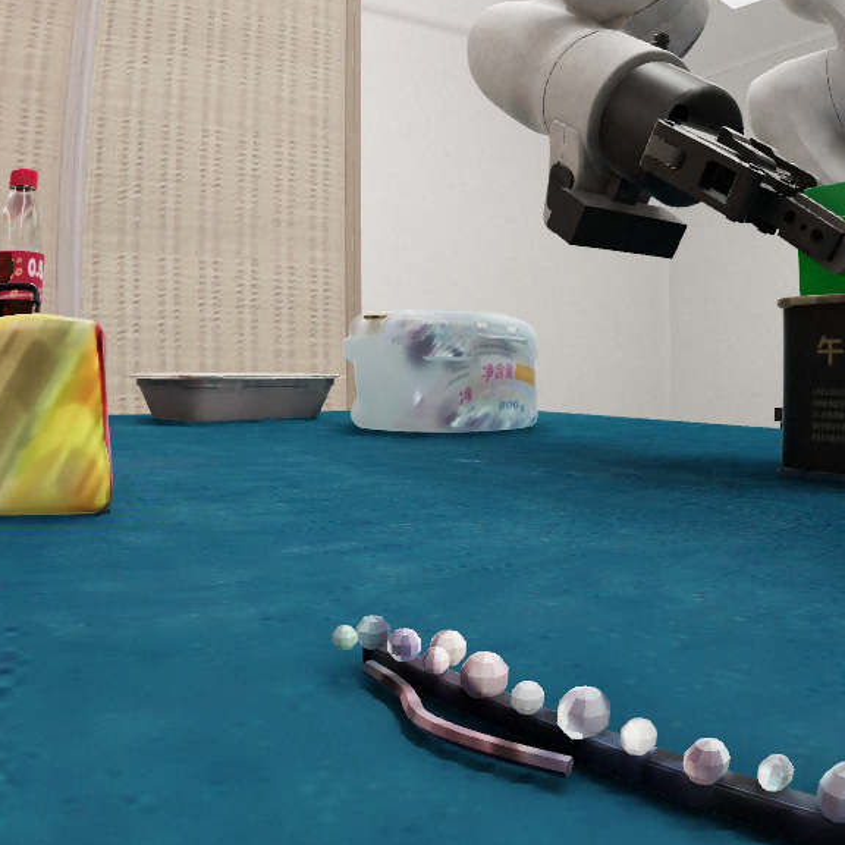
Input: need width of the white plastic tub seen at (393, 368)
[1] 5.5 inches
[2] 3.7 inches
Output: 2
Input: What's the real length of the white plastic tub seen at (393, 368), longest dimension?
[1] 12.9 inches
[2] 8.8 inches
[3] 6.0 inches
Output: 3
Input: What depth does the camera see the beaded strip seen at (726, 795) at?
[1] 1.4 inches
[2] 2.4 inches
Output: 2
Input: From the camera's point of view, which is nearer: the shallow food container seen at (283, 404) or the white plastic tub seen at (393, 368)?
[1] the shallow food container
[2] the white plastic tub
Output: 2
